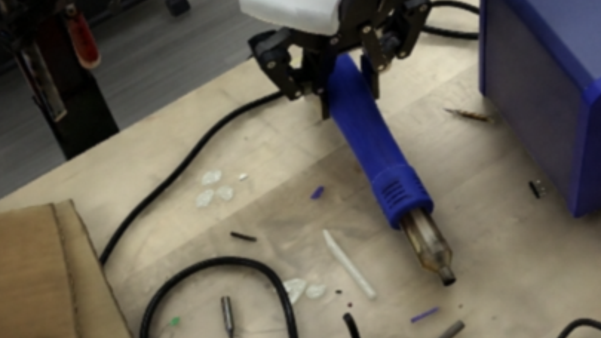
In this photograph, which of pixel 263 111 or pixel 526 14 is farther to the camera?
pixel 263 111

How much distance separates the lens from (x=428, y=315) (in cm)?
69.5

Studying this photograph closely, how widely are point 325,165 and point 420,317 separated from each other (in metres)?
0.162

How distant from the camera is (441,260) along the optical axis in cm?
69.3

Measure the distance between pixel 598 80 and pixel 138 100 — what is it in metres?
1.654

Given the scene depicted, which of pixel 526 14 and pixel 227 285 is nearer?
pixel 526 14

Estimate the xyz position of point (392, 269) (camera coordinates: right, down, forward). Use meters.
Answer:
(0.068, 0.074, 0.725)

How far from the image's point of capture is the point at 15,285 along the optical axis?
0.712 metres

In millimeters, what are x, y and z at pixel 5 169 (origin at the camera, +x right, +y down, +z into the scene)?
(-621, 2, 2110)

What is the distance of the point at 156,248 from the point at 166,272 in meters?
0.025

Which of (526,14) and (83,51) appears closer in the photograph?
(526,14)

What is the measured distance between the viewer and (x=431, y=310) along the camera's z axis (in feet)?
2.286

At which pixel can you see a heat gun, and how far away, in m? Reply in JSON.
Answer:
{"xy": [380, 150], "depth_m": 0.741}

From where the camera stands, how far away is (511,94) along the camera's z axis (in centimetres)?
75.3

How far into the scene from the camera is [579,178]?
68.6 cm

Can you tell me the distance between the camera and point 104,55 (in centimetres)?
228.9

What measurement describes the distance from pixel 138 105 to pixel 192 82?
128mm

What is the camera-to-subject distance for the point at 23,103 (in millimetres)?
2228
